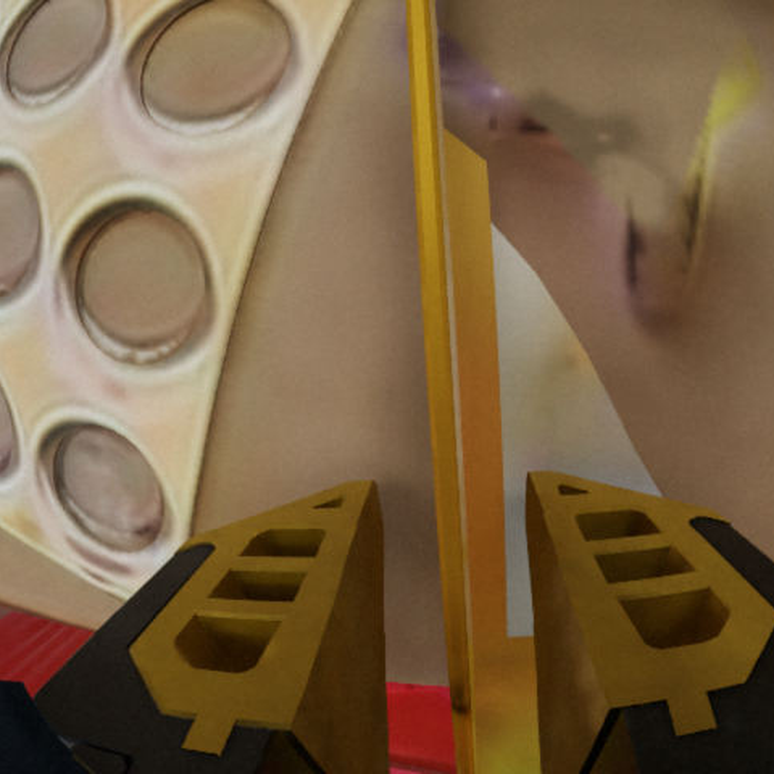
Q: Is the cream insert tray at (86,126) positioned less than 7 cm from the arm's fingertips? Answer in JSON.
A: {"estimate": false}
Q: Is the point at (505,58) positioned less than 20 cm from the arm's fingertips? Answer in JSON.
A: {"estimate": true}
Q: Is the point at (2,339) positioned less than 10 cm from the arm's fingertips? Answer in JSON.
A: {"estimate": false}
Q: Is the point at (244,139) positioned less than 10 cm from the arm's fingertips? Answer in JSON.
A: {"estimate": true}
